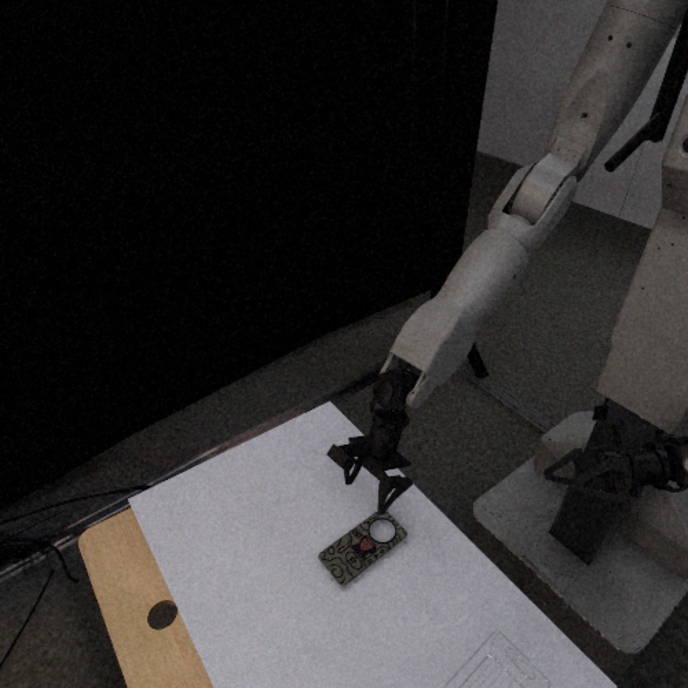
What is the depth value of the surface at (142, 39)? No need to be exact.
=> 1.4 metres
Estimate the real-world distance between the rounded rectangular slab at (351, 551) and the surface at (147, 288). No need to be exact.
=> 1.2 metres
The rounded rectangular slab at (351, 551) is how far from the camera? No need to be exact.
=> 0.9 metres
Checking: how far is the surface at (406, 295) from the surface at (423, 263)? No need to be exact.
=> 0.2 metres
What's the camera depth reading for the surface at (654, 47)? No need to be exact.
=> 0.7 metres
Which of the surface at (147, 288) or the surface at (607, 516) is the shorter distance from the camera?
=> the surface at (607, 516)
What's the as-the-crow-flies distance from the surface at (142, 39) to the surface at (654, 47)? No need to be exact.
=> 1.3 metres
Camera-to-surface at (406, 295) range? No need to be exact.
=> 2.6 metres
